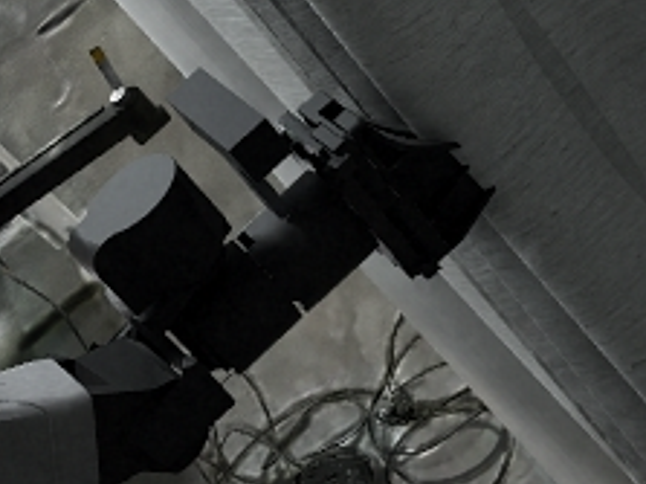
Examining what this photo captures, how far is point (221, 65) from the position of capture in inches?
86.67

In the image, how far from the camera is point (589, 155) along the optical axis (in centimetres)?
118.4

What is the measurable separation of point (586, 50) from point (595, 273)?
142 mm

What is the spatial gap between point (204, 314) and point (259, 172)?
91 mm

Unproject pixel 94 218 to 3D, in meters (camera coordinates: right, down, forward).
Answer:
(-0.117, -0.012, 1.105)

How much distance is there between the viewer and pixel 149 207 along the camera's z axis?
3.544 ft

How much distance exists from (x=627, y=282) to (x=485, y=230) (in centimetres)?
8.9

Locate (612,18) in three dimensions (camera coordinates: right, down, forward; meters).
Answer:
(0.156, -0.120, 1.141)

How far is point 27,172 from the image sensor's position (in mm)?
1603

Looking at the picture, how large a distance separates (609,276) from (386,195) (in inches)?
6.72

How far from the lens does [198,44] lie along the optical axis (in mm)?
2182

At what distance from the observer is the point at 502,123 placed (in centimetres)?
115.6

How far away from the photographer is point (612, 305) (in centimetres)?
123.6

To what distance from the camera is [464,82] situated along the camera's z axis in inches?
44.75

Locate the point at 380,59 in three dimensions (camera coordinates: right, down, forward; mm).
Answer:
(30, -95, 1116)

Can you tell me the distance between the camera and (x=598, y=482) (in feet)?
8.556
